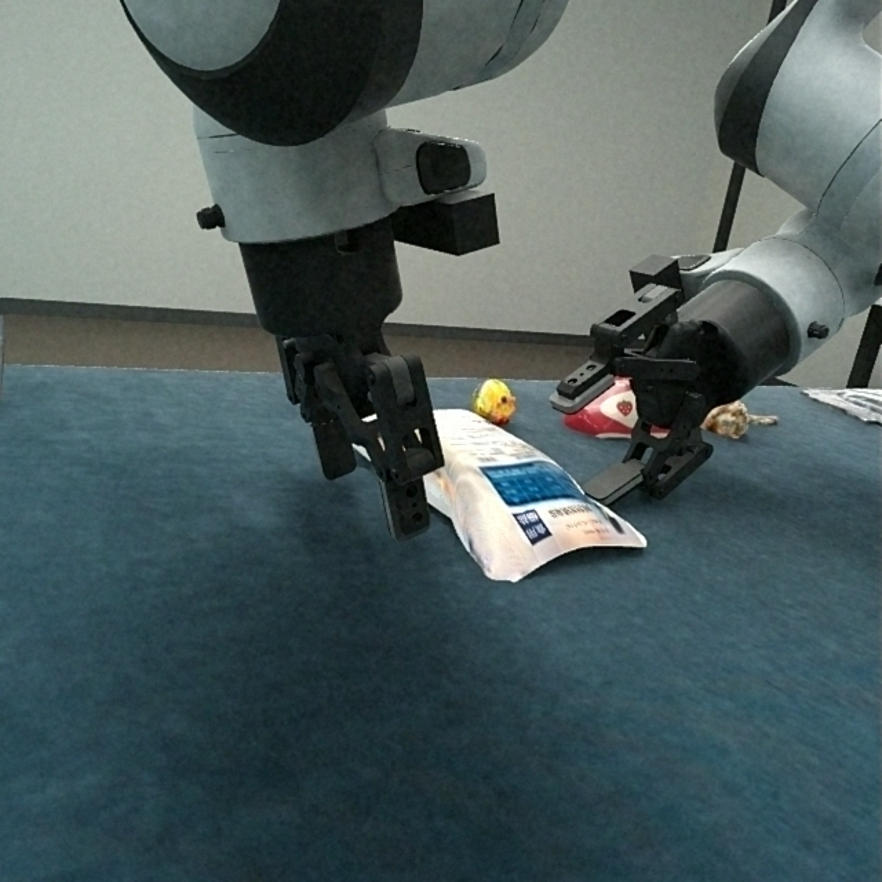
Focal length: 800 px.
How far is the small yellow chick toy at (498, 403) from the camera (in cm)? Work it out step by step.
Actual size ~ 3.8 cm
Endpoints: (474, 391), (513, 411)
Size in pixels = sqrt((513 - 474)**2 + (411 - 391)**2) = 44 px
Distance from the camera = focal length * actual size / size in pixels = 800 * 3.8 / 44 = 69.1 cm
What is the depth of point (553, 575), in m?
0.427
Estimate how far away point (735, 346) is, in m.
0.516
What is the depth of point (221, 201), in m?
0.359
